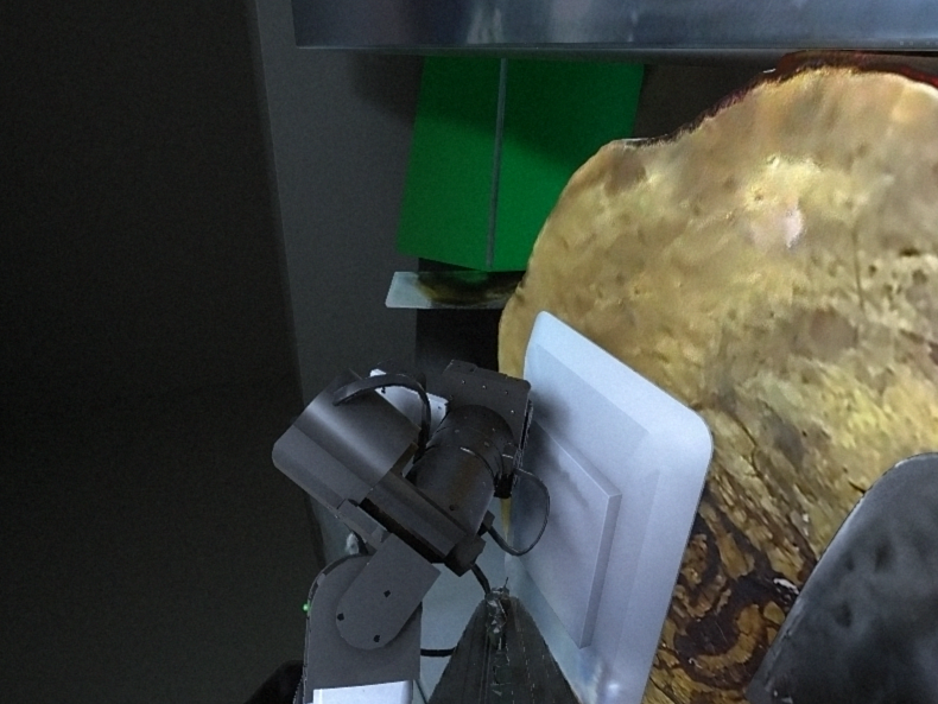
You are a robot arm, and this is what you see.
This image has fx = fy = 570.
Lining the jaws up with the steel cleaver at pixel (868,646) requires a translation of 19cm to the right and 16cm down.
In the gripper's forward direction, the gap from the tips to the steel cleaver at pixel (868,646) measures 14cm.
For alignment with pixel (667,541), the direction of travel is right.
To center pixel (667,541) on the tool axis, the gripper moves 12cm to the right and 19cm down.
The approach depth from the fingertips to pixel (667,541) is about 27cm.
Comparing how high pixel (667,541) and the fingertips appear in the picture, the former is higher.
